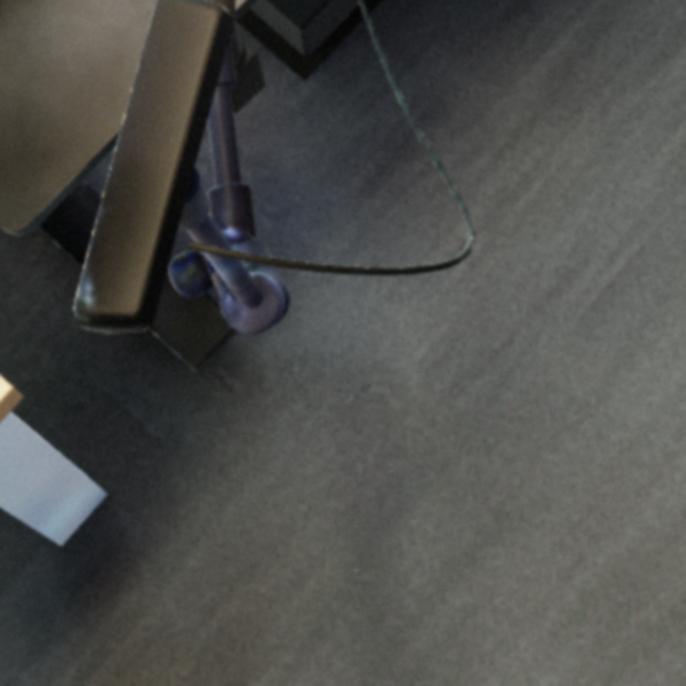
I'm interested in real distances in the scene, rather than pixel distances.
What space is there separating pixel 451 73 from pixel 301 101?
17.1 centimetres

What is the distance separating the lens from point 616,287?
7.043 ft

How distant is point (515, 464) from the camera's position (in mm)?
2108

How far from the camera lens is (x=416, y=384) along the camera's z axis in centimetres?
213.2

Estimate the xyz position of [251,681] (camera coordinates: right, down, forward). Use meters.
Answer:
(-0.097, 0.362, 2.068)

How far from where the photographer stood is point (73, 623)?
6.854 feet

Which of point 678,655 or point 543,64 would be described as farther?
point 543,64

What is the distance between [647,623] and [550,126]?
22.07 inches

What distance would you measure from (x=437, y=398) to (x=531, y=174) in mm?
274

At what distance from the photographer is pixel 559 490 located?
2.100m

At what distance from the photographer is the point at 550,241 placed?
2.161 metres

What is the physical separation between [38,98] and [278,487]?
2.513ft

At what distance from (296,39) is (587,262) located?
402 mm

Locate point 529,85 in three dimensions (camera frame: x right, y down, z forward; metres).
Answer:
(0.208, -0.287, 2.201)

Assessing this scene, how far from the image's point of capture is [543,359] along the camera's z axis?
6.995ft

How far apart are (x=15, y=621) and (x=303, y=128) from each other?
2.080 ft

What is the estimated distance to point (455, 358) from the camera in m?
2.136

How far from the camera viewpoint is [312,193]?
2.183 m

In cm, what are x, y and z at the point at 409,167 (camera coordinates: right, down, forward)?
(7.4, -19.6, 218.6)
